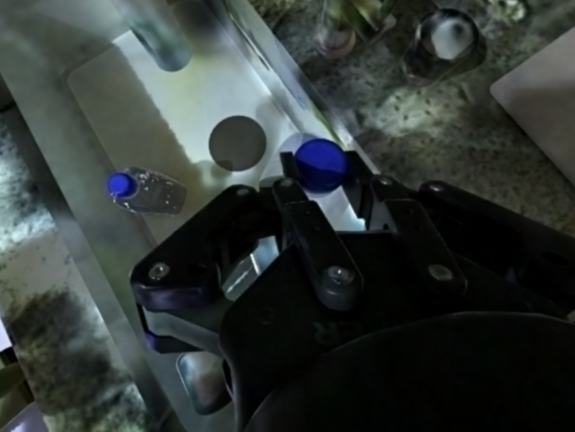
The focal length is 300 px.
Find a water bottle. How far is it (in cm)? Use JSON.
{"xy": [155, 191], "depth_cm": 41.7}
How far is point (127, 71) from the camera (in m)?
0.604
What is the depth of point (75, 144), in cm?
51.0
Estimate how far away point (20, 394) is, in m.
0.347
